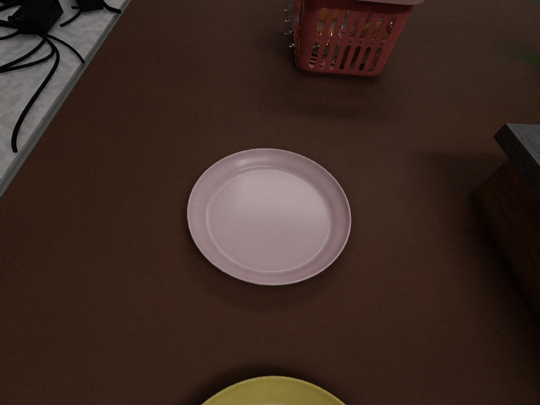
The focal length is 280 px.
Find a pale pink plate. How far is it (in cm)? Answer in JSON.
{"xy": [253, 197], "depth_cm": 35.8}
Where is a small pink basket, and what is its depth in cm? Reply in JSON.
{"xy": [386, 10], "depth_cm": 44.0}
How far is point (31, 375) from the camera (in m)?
0.237
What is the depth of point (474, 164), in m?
0.432
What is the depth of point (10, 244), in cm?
30.2
